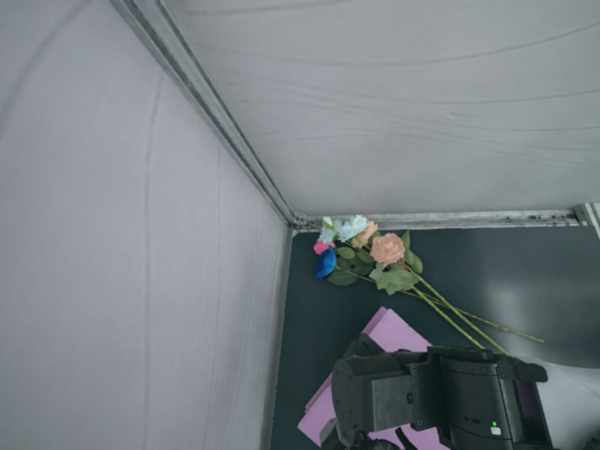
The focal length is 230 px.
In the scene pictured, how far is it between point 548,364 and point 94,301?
0.354 m

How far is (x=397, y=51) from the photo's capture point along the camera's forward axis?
0.228m

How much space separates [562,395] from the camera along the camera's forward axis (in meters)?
0.137

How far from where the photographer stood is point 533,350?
0.376 meters

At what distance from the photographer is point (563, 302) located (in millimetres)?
385

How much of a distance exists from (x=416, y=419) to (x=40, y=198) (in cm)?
32.1

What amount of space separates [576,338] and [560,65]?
504mm

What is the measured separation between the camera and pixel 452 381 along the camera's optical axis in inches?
7.00

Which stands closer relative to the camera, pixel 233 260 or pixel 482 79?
pixel 482 79

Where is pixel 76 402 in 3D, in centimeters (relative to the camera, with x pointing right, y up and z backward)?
(-14.8, -12.3, -19.2)

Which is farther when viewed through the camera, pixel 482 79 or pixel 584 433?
pixel 482 79

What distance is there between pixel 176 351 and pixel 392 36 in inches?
15.67

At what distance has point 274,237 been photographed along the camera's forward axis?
22.78 inches

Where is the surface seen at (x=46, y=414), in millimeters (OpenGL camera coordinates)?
(-152, -119, -177)

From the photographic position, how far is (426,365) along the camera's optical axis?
0.207m

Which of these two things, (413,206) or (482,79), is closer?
(482,79)

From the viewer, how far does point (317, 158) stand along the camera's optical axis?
412 mm
